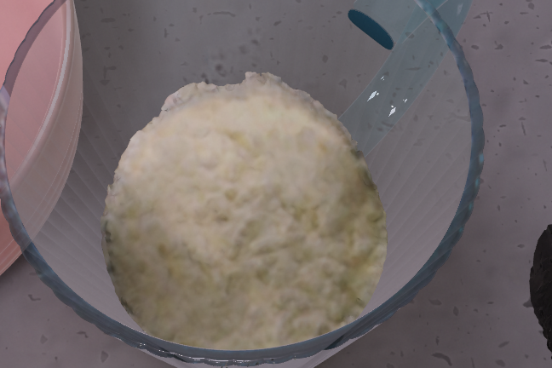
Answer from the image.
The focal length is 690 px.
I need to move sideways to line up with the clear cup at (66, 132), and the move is 3.2 cm left.
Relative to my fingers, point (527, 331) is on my right.
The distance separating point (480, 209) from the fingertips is 15.1 cm.
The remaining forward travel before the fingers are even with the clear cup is 5.2 cm.
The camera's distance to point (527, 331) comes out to 20.8 cm.
